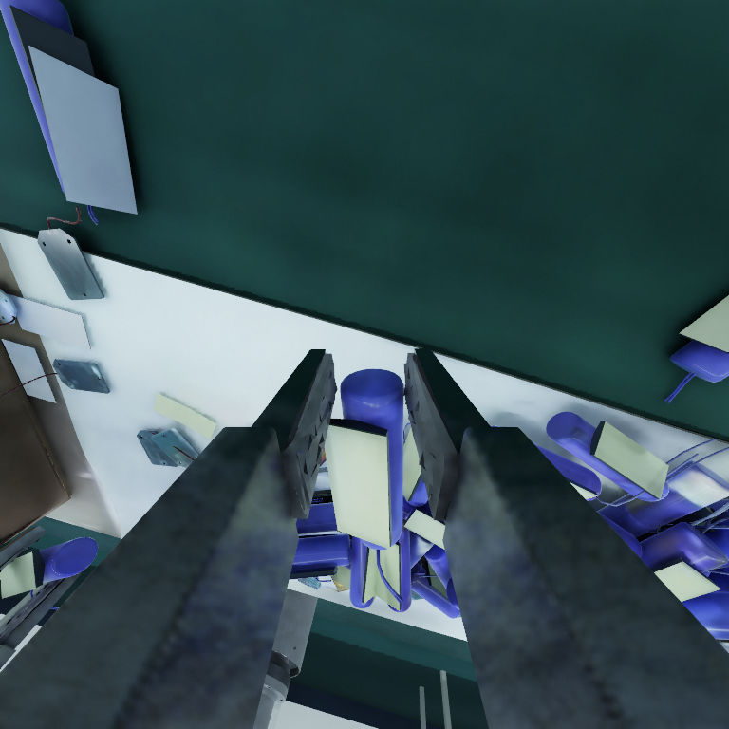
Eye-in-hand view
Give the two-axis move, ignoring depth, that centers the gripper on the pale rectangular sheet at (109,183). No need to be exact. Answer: 12 centimetres to the left / 6 centimetres up
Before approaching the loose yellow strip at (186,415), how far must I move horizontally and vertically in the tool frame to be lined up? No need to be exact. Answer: 13 centimetres to the left / 8 centimetres down
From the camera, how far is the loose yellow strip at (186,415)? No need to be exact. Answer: Approx. 18 centimetres
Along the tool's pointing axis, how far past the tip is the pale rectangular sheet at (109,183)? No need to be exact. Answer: Approx. 7 centimetres
